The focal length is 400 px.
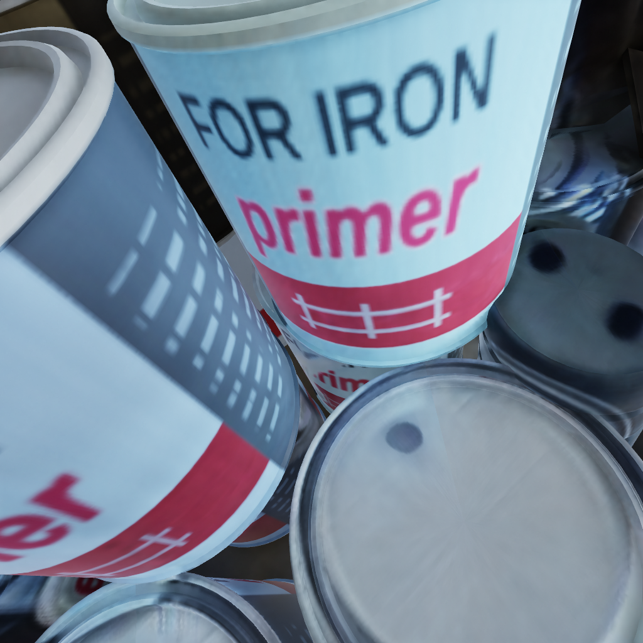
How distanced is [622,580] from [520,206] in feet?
0.320

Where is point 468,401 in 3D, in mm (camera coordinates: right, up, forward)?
(49, -27, 132)

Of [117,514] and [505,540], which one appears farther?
[505,540]

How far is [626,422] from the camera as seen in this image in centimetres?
11.9

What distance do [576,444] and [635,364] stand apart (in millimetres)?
28

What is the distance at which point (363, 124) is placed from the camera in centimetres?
6.9

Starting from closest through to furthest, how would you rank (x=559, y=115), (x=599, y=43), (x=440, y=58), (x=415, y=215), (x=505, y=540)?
(x=440, y=58), (x=415, y=215), (x=505, y=540), (x=599, y=43), (x=559, y=115)

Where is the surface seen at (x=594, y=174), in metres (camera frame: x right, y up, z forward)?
(0.119, 0.064, 0.174)

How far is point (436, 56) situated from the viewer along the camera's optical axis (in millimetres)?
62

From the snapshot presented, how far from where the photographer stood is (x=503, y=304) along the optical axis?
13.3 centimetres

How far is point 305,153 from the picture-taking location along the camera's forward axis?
7.5cm

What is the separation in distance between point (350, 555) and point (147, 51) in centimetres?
13.2

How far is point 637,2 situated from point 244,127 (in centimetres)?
16.0

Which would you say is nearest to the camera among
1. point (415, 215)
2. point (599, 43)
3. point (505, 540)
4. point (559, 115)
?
point (415, 215)

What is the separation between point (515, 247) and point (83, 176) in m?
0.115

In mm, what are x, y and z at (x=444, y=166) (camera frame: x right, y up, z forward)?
(24, 31, 79)

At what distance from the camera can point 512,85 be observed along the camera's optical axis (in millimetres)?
72

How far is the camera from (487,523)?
0.369ft

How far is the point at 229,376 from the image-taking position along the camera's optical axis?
9.4cm

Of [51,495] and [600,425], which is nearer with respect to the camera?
[51,495]

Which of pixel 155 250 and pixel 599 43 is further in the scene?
pixel 599 43

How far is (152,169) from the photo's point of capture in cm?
7.2

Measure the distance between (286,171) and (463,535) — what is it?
0.107m
